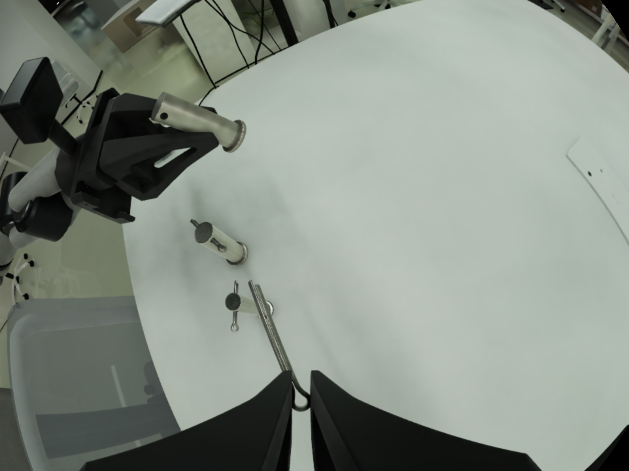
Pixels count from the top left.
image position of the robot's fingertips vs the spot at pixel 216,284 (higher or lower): Lower
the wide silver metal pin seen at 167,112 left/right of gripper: Left
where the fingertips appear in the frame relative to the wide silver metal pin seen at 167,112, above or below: Below
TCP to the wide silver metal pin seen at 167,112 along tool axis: 0.060m
